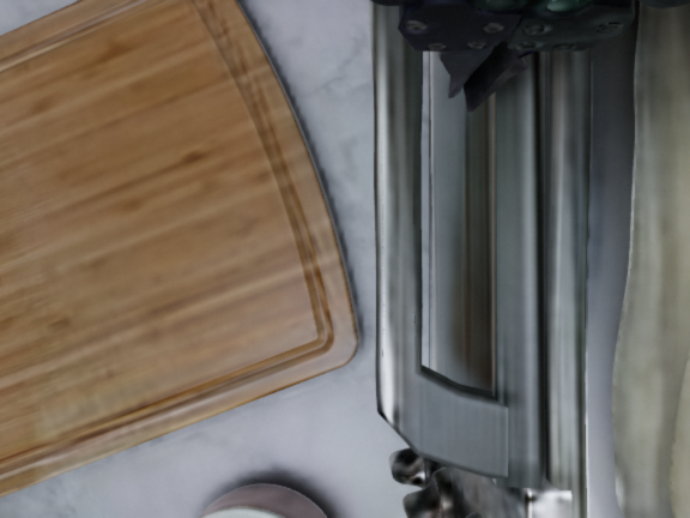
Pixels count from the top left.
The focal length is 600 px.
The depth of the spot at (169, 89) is 41.7 cm.
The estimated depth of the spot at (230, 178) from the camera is 41.1 cm.
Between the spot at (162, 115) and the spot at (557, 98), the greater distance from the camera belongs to the spot at (162, 115).
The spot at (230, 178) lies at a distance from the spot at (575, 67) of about 26.0 cm.
